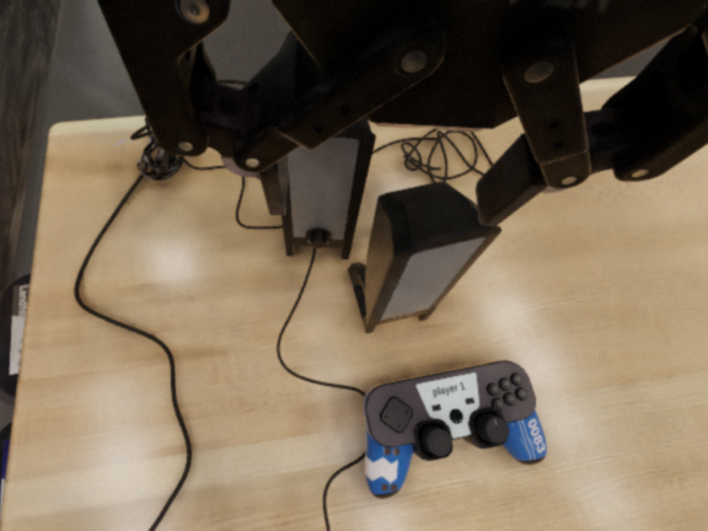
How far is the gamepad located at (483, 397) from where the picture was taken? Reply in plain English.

The gamepad located at (483, 397) has a depth from the camera of 29.5 cm.

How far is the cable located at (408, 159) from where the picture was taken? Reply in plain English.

The cable located at (408, 159) sits 39.0 cm from the camera.

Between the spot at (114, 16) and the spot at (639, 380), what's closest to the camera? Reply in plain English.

Comparing the spot at (114, 16) and the spot at (639, 380), the smaller distance from the camera belongs to the spot at (114, 16).

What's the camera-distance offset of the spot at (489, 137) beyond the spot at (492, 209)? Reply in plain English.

With the spot at (492, 209) set to zero depth, the spot at (489, 137) sits at 28.0 cm.

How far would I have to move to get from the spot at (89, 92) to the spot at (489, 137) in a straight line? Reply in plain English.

The real-world distance between the spot at (89, 92) and the spot at (489, 137) is approximately 185.5 cm.

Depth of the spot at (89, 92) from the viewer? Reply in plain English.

The camera sees the spot at (89, 92) at a depth of 151.7 cm.

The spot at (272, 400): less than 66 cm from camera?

Yes

